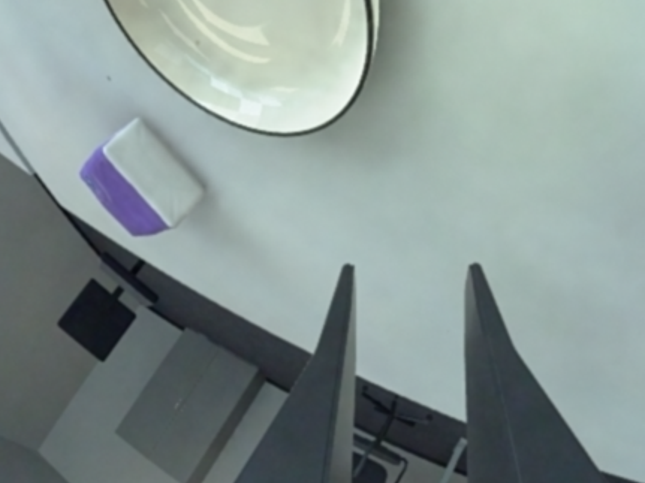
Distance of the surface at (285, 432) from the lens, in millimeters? about 99 mm
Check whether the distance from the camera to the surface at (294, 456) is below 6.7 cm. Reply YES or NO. NO
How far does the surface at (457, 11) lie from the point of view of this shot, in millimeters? about 185 mm
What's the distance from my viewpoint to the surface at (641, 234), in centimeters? about 22.3 cm
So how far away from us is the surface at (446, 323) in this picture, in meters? about 0.428 m
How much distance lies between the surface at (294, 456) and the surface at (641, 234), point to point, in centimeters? about 21.9 cm
